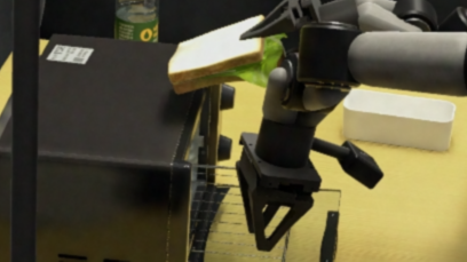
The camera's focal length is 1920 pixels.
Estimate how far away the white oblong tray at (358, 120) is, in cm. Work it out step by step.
Real span ≈ 15.5 cm
Edge pixels: (342, 112), (453, 127)
Span in the image = √((453 - 342)² + (127 - 112)²) = 112 px
Depth = focal length · real span / span in the image = 1920 · 15.5 / 112 = 265.7 cm
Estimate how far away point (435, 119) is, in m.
2.750
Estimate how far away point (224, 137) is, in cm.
252.8
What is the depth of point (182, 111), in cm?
232.0
